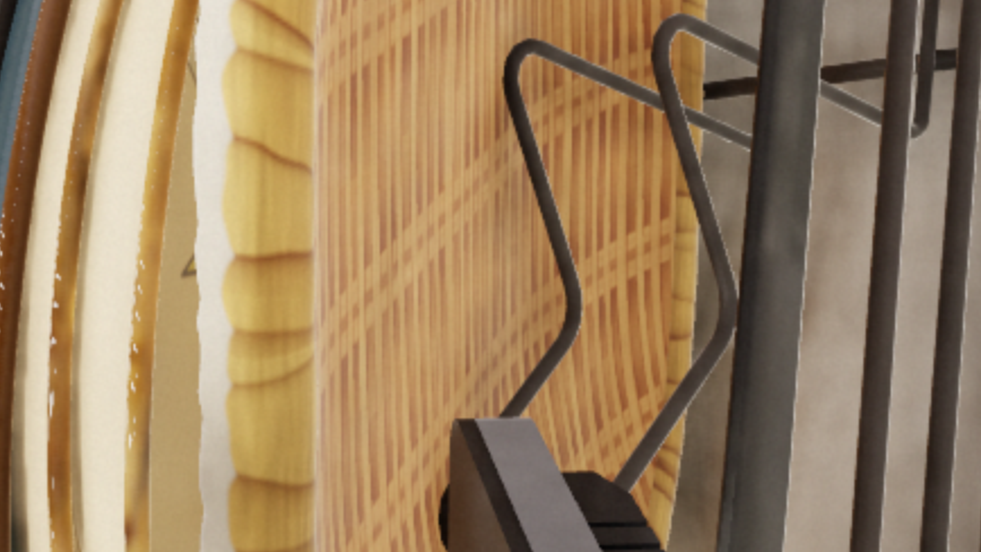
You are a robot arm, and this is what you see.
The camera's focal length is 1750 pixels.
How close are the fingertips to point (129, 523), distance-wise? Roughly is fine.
3 cm
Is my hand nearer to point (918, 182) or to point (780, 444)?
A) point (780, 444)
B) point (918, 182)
A) point (780, 444)
